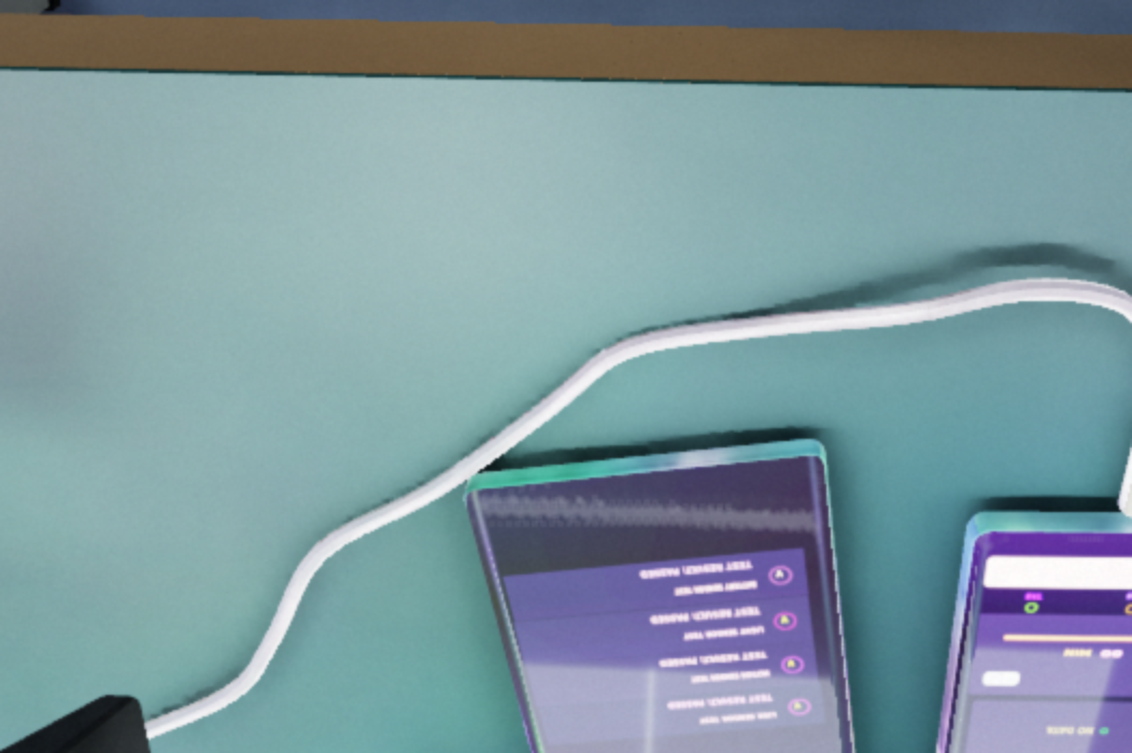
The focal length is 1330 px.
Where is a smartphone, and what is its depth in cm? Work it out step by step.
Location: (741, 723)
Endpoints: (508, 668), (843, 635)
Span in pixels = sqrt((843 - 508)^2 + (668 - 635)^2) = 337 px
Actual span: about 7.3 cm
Distance = focal length * actual span / span in pixels = 1330 * 7.3 / 337 = 28.8 cm
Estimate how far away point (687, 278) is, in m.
0.252
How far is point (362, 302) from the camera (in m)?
0.257
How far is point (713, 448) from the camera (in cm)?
27.1
